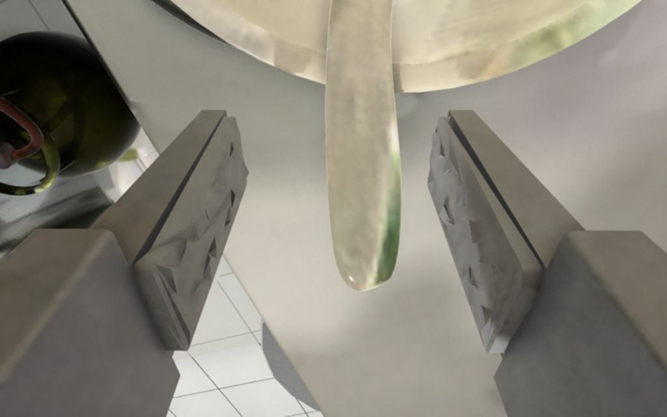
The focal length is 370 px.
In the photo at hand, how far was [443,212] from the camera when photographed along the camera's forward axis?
0.202ft

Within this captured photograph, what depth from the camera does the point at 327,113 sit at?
0.300 ft

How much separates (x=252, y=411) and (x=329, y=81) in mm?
1619

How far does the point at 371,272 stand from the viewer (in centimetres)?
9.4

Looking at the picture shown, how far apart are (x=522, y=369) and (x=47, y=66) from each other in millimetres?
749

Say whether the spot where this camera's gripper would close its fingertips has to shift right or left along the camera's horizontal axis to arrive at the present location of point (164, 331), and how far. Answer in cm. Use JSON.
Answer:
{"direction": "left", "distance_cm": 2.0}

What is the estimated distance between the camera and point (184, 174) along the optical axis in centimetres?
5.0

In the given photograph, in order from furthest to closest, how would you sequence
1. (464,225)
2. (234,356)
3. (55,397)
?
(234,356) > (464,225) > (55,397)

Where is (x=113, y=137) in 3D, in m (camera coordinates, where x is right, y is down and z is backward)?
(-0.392, -0.127, -0.663)

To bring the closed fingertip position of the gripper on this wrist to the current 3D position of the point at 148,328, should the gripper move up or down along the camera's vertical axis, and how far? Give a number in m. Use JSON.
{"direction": "down", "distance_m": 0.024}

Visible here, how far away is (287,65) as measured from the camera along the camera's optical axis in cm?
9.1

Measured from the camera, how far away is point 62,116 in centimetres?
59.0

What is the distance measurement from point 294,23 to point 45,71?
2.192 ft

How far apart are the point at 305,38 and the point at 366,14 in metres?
0.02

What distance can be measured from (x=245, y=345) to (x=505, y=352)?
1307mm

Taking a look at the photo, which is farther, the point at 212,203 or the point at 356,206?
the point at 356,206

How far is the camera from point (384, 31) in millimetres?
88

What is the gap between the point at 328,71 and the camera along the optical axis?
9.0cm

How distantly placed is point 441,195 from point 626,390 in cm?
4.1

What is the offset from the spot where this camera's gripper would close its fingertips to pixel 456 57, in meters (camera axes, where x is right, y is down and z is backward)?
(0.030, -0.027, -0.021)

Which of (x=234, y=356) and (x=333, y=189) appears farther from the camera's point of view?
(x=234, y=356)

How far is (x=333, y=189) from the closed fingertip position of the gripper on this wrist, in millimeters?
21

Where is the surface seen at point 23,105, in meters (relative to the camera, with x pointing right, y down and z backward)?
(-0.477, -0.158, -0.571)

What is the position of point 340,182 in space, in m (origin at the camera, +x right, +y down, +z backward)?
(0.002, -0.006, -0.092)

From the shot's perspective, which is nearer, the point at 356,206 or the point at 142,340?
the point at 142,340

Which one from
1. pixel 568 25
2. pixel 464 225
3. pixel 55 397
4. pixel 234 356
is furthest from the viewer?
pixel 234 356

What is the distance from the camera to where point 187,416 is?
4.829 feet
